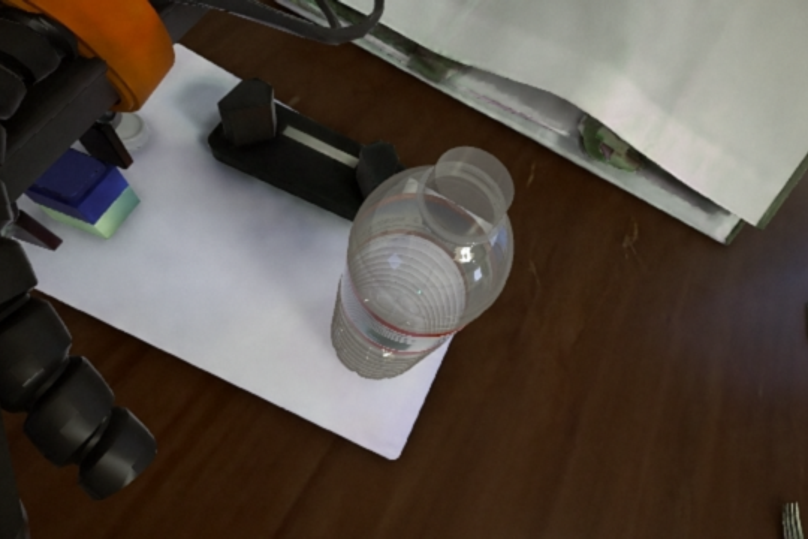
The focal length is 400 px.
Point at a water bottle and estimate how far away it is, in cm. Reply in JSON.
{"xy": [455, 216], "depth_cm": 11.3}
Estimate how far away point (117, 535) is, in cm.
21.0
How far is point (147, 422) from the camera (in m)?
0.231
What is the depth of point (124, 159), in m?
0.241
